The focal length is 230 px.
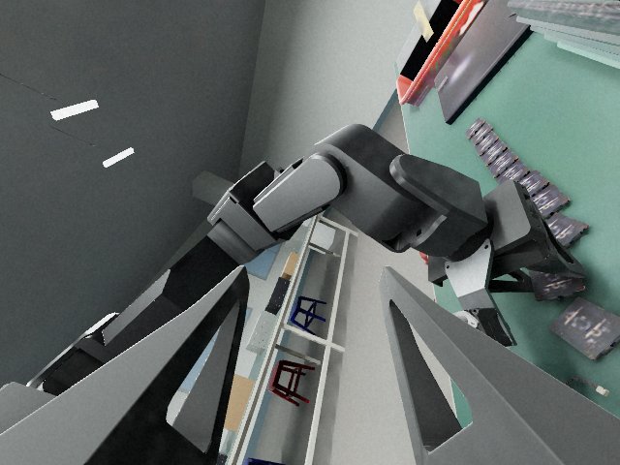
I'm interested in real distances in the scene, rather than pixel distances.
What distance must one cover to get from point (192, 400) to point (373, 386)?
1.925 meters

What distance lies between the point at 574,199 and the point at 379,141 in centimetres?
22.6

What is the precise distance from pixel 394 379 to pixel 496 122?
5.114 ft

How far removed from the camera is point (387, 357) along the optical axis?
1601mm

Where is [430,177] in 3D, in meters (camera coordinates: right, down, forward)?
(0.096, -0.044, 0.180)

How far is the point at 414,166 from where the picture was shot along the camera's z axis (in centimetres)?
18.2

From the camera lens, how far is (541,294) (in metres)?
0.222

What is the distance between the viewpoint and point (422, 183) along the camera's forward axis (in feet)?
0.563

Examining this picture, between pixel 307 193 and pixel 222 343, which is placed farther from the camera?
pixel 307 193

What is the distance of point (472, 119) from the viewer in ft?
1.596

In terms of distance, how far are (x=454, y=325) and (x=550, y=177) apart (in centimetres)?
34.0

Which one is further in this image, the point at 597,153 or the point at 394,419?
the point at 394,419

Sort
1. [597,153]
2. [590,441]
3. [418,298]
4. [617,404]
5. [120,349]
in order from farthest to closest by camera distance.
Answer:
[120,349]
[597,153]
[617,404]
[418,298]
[590,441]

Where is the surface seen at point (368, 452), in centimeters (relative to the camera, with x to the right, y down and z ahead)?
(36.2, 136.1, 139.4)

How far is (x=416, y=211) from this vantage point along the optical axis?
0.183 metres

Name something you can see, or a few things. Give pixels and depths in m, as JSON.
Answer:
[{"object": "dark circuit board", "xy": [582, 330], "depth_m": 0.189}, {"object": "flat dark slab", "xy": [487, 50], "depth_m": 0.514}]

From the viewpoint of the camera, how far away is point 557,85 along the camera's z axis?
32.0 cm

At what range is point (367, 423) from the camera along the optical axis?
4.958 feet
